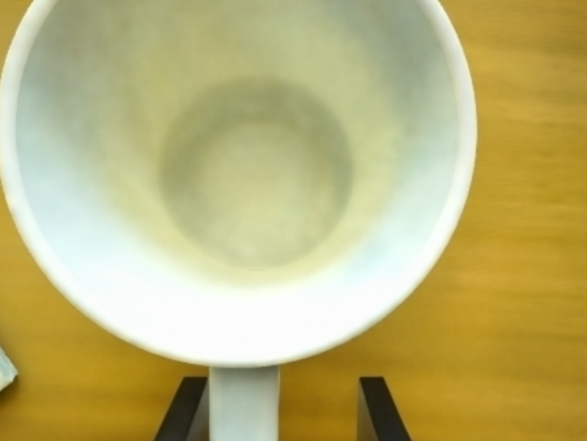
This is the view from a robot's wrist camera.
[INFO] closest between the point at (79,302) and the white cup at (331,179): The point at (79,302).
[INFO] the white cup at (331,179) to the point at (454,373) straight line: 9.6 cm.
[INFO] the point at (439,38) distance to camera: 8.1 cm.
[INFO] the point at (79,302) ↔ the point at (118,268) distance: 1.4 cm.
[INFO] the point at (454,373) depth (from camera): 17.1 cm.
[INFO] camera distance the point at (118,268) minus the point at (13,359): -7.4 cm.
